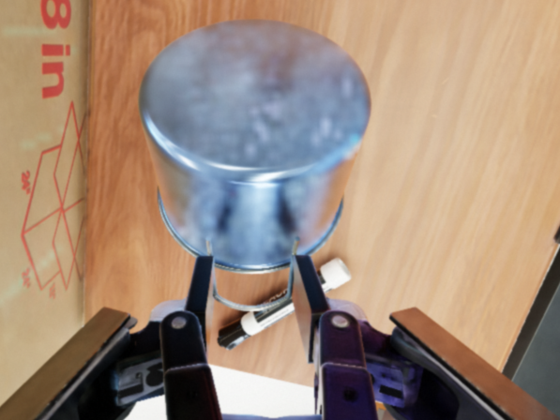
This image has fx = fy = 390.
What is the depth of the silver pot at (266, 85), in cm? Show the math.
True size ≈ 7.8 cm
Opposite edges: (143, 131), (344, 189)
Apparent size = √((344 - 143)² + (189 - 131)²) = 209 px
Distance = focal length × true size / apparent size = 390 × 7.8 / 209 = 14.6 cm
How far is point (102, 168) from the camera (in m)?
0.303
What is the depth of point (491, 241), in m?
0.278
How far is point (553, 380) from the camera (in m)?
0.324
